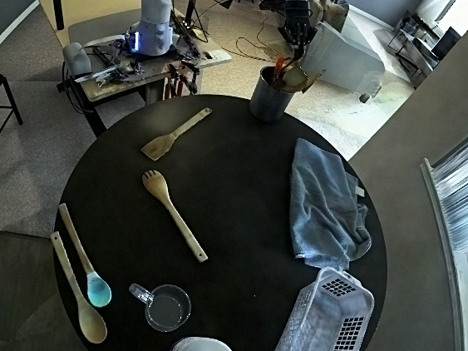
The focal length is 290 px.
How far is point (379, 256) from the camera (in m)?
0.852
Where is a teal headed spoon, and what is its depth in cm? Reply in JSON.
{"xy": [96, 295], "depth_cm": 62.5}
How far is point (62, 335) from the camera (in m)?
1.201
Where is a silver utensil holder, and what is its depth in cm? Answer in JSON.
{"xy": [266, 103], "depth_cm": 90.1}
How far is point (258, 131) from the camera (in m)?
0.950
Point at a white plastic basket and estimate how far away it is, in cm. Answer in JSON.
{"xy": [313, 323], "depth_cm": 71.4}
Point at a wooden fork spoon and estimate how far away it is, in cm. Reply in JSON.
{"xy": [159, 182], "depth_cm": 78.2}
